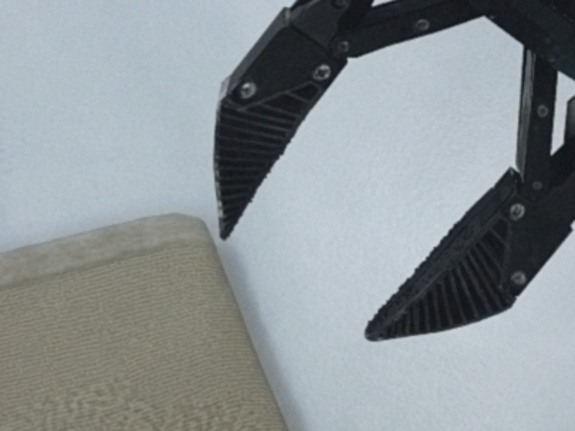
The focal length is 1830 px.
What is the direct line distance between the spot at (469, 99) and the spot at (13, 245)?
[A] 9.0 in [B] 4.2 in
[A]
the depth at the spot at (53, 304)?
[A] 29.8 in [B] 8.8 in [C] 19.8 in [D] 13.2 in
[A]
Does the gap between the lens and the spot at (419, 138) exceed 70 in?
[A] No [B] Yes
[A]
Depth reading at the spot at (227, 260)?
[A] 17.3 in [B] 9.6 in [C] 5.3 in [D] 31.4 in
[D]
